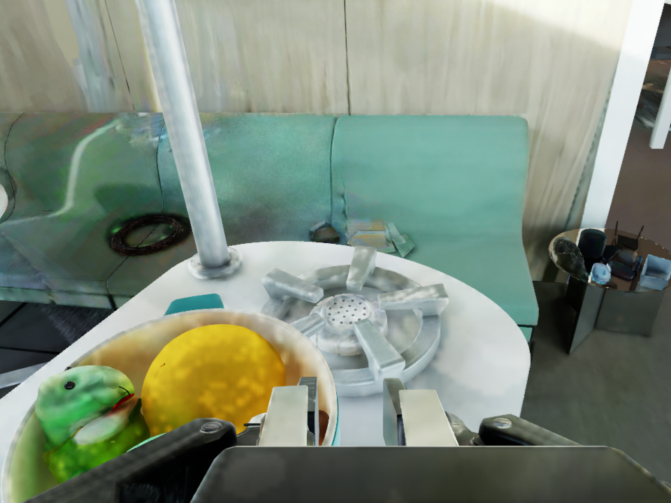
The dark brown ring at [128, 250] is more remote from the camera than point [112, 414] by 178 cm.
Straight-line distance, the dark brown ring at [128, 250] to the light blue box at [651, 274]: 199 cm.
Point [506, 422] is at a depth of 13 cm.
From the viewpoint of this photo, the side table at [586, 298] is 184 cm away.
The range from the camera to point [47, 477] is 20 cm.
